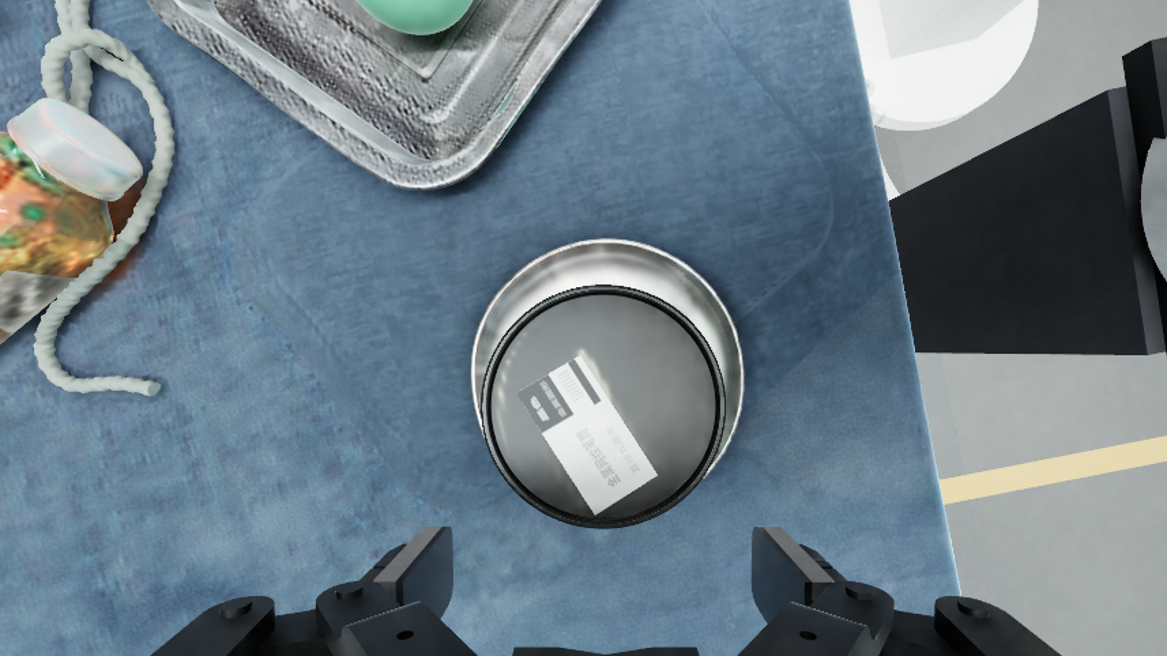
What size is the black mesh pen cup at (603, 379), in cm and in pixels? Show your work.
Physical span ≈ 8.2 cm
Edge pixels: (603, 284), (603, 529)
Span in pixels = 529 - 284 = 245 px
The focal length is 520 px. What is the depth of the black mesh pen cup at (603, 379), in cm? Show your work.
Depth = focal length × physical span / span in pixels = 520 × 8.2 / 245 = 17.4 cm
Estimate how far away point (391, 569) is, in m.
0.12
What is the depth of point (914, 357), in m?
0.27
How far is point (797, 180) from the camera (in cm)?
26.8
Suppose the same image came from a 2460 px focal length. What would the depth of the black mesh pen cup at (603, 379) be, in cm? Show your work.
Depth = focal length × physical span / span in pixels = 2460 × 8.2 / 245 = 82.3 cm
